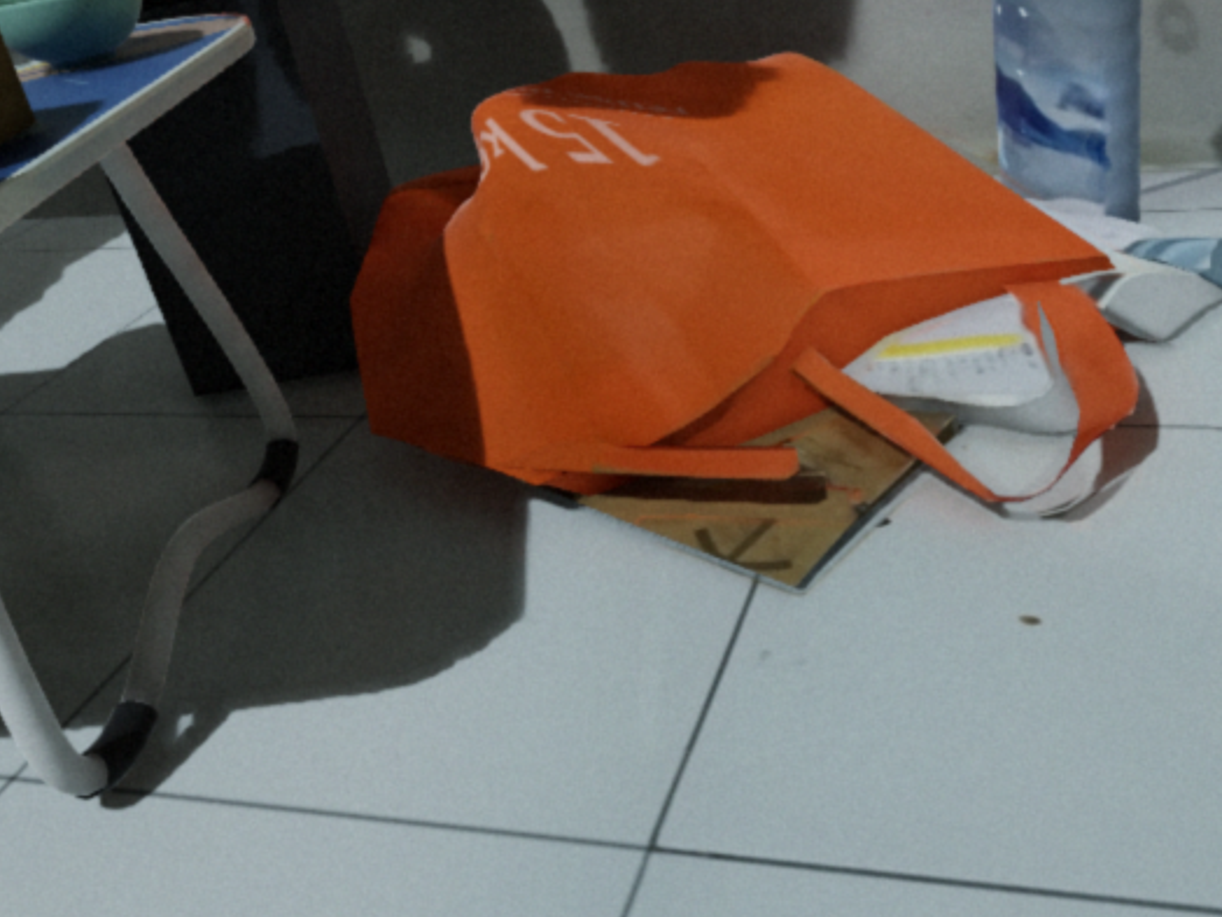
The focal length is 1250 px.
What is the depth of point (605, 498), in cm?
68.0
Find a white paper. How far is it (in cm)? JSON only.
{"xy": [1020, 386], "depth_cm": 67.4}
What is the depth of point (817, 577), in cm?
60.4
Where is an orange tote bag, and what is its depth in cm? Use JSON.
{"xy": [682, 320], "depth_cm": 70.6}
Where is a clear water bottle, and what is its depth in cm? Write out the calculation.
Location: (1062, 89)
Edges: (991, 9), (1142, 9)
Span in pixels = 1142 − 991 = 151 px
Real span ≈ 9.2 cm
Depth = focal length × real span / span in pixels = 1250 × 9.2 / 151 = 76.2 cm
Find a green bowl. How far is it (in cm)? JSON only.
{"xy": [106, 17], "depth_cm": 59.4}
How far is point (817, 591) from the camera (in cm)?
59.5
